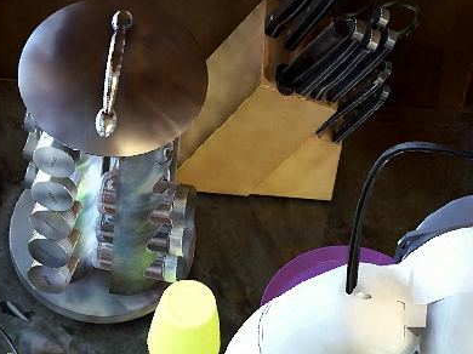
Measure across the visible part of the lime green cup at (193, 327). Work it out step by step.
Actual size ~ 7.1 cm
Edges: (150, 327), (219, 327)
Size in the image = 219 - 150 = 69 px
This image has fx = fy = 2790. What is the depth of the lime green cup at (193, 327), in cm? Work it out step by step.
Depth = focal length * actual size / size in the image = 2790 * 7.1 / 69 = 287.1 cm
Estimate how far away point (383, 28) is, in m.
2.775
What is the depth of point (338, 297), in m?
2.222
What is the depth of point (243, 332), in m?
2.314
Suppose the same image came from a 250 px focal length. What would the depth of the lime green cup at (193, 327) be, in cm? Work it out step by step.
Depth = focal length * actual size / size in the image = 250 * 7.1 / 69 = 25.7 cm
